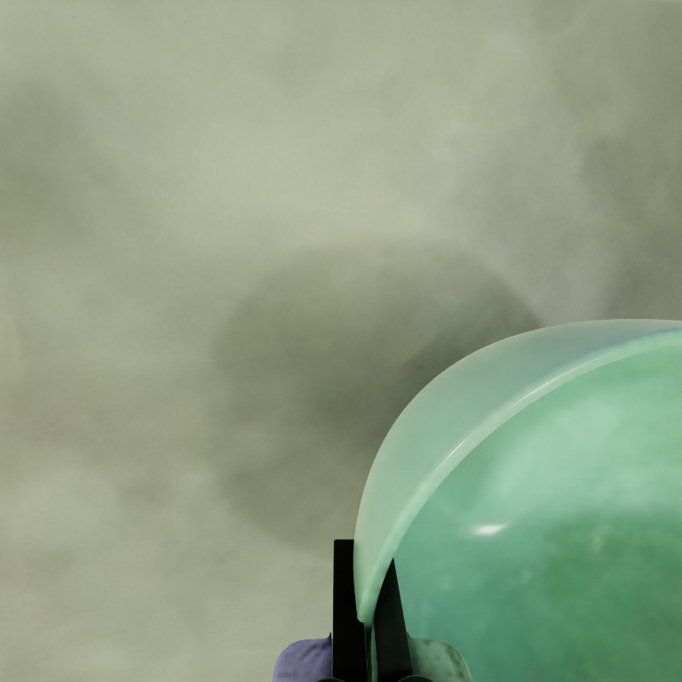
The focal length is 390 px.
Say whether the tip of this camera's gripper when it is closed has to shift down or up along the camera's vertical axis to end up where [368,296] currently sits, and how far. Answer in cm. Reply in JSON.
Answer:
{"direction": "up", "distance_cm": 8.6}

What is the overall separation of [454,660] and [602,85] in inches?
7.74

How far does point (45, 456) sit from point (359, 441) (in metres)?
0.13

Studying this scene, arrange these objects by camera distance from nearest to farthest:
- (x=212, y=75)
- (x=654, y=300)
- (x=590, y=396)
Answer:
(x=212, y=75) < (x=590, y=396) < (x=654, y=300)

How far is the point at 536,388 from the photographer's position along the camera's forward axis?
79mm

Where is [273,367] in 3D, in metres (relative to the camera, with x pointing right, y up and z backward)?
(-0.028, -0.011, -0.162)

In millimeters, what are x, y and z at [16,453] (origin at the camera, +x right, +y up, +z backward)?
(-130, -45, -156)

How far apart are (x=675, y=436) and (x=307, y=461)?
0.14 m

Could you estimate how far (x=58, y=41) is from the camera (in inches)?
4.82

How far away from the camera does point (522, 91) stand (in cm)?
14.7

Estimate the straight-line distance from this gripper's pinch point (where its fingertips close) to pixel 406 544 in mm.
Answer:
47

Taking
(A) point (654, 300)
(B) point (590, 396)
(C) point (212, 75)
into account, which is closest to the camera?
(C) point (212, 75)

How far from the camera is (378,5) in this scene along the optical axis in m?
0.13

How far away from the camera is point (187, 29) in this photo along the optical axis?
0.415 feet

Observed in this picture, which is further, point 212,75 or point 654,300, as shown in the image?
point 654,300

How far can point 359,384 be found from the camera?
17.0 centimetres

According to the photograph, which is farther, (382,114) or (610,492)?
(610,492)

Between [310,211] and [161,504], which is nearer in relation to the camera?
[310,211]

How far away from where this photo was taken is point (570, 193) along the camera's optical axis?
16.1cm

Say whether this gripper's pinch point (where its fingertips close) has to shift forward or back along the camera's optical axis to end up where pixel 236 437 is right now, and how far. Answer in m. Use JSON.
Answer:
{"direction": "forward", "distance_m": 0.052}

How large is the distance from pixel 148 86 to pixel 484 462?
189 mm

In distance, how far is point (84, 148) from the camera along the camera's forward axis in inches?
5.17

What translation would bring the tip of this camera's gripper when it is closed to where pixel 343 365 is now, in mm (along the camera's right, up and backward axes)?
(-6, 57, -50)

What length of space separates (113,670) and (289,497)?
0.416 feet

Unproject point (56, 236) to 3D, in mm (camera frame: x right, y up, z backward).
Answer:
(-100, 37, -137)

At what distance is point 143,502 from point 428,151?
0.19 metres

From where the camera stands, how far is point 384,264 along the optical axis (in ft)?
0.52
